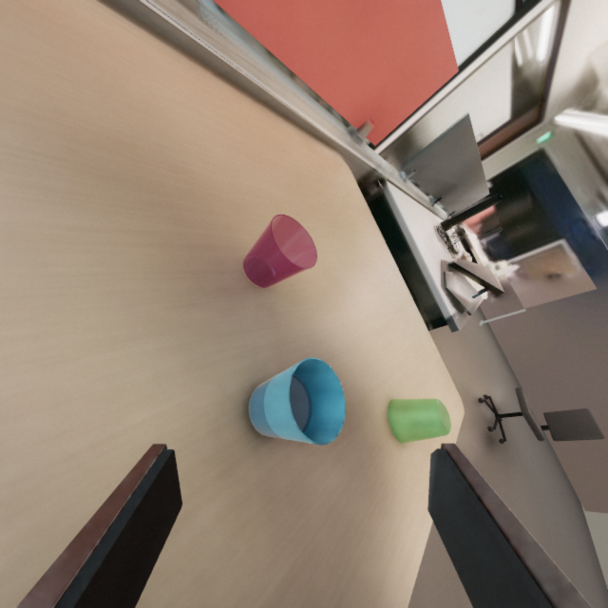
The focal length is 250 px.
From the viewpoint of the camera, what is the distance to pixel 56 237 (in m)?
0.209

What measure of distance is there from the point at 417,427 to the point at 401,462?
0.069 metres

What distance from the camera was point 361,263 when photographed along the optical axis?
62.8 centimetres

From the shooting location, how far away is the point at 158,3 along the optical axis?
15.63 inches

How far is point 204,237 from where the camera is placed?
0.317 m

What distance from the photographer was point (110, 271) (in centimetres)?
22.7

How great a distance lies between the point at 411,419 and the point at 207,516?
338 millimetres

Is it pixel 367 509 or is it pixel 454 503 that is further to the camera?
pixel 367 509

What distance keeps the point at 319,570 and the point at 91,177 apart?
46.3 cm

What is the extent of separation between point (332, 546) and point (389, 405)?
237mm

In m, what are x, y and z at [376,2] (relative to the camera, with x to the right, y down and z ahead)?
(0.156, -0.648, 0.530)

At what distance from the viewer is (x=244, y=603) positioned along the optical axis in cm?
20.1

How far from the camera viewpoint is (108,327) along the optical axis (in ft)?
0.689

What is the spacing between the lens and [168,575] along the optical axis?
177mm

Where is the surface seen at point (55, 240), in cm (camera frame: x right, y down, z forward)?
(-20.9, -5.3, 20.8)

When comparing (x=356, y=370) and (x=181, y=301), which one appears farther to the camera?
(x=356, y=370)

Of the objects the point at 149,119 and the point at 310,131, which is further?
the point at 310,131
